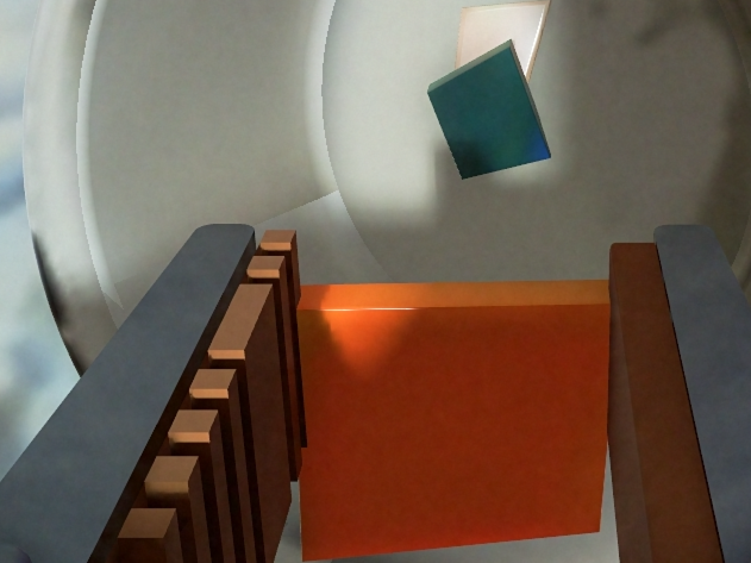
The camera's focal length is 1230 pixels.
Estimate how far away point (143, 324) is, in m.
0.072
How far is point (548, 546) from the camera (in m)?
0.119
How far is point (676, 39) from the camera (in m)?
0.171
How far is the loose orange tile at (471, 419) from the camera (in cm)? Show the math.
Actual size ≈ 2.1 cm
Edge pixels: (305, 423), (606, 417)
Size in the image = sqrt((606 - 305)^2 + (423 - 417)^2) = 301 px
Depth = focal length * actual size / size in the image = 1230 * 2.1 / 301 = 8.6 cm
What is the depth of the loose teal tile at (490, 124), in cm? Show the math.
Actual size ≈ 1.6 cm
Edge pixels: (468, 63), (507, 168)
Size in the image = sqrt((507 - 468)^2 + (168 - 63)^2) = 112 px
Depth = focal length * actual size / size in the image = 1230 * 1.6 / 112 = 17.6 cm
